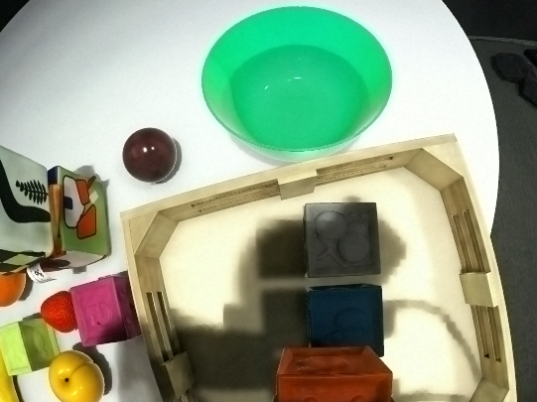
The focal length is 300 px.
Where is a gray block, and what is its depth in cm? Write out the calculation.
Position in the image: (330, 238)
Endpoints: (303, 240), (379, 237)
Apparent span = sqrt((379 - 303)^2 + (240 - 237)^2) = 76 px
Real span: about 5.5 cm
Distance = focal length * real span / apparent span = 300 * 5.5 / 76 = 21.7 cm
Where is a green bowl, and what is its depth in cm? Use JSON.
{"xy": [308, 101], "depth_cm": 29.3}
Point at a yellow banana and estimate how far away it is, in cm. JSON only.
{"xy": [3, 386], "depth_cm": 20.5}
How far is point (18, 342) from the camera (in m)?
0.20
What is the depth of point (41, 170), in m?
0.18
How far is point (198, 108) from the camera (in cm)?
29.2
